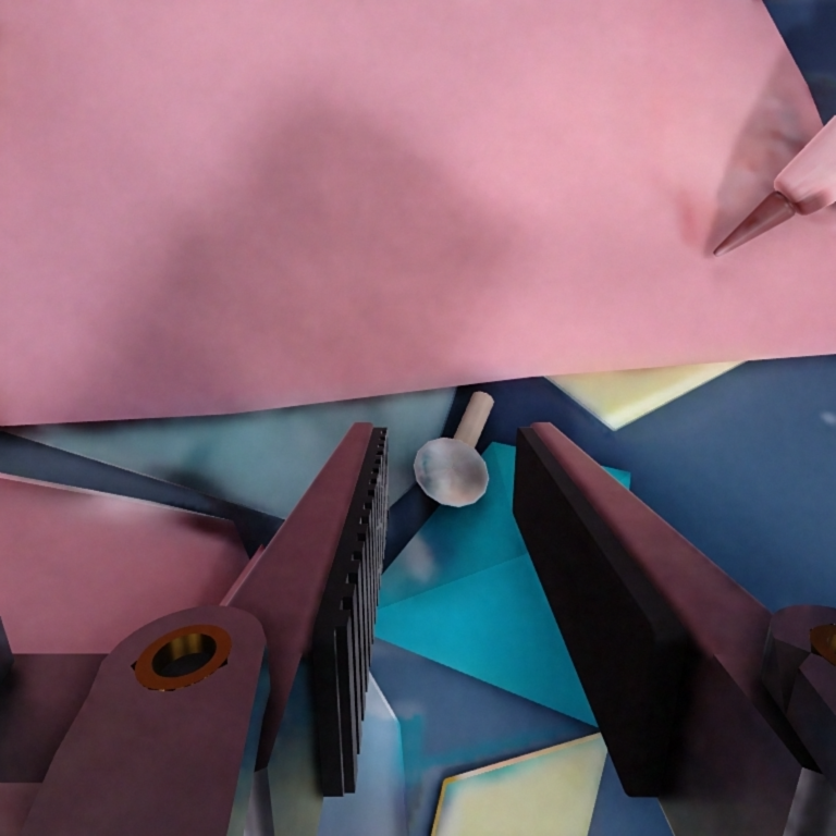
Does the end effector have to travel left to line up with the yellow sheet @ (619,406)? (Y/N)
N

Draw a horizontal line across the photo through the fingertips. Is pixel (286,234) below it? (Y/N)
N

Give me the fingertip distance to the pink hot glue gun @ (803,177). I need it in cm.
10.9cm

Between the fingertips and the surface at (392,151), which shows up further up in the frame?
the surface at (392,151)

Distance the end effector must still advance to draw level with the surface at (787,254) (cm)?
4.7cm

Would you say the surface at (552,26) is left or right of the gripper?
right

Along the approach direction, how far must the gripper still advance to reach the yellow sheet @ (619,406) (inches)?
1.0in

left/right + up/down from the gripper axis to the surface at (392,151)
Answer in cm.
left by 1.5cm; up by 7.6cm

